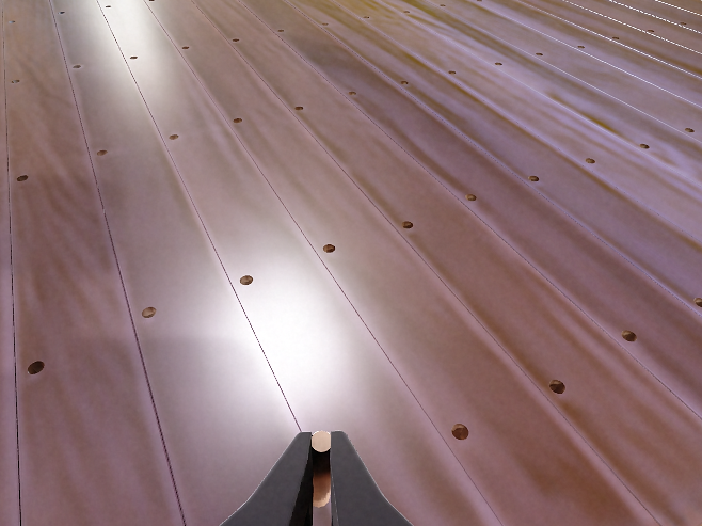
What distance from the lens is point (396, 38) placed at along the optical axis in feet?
1.273

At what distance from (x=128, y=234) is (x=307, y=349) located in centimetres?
10.5

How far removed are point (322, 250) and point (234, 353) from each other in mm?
62

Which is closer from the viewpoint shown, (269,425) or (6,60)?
(269,425)

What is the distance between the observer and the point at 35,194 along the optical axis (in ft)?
0.777

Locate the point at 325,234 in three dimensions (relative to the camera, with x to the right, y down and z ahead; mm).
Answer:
(-11, -13, 219)

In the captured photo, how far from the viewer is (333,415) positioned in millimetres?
157

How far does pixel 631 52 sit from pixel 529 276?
27.9 cm

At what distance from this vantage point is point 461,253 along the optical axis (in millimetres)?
212

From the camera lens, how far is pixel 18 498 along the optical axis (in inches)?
5.41

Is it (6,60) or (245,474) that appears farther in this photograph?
(6,60)

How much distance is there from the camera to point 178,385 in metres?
0.164

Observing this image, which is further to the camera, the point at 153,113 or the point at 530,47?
the point at 530,47

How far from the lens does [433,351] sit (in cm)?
17.5

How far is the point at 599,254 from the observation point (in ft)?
0.698

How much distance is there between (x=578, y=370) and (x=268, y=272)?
0.405 feet

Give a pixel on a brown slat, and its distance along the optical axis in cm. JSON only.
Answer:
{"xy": [545, 468], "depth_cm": 14.6}

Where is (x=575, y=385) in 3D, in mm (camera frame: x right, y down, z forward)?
(77, 42, 166)
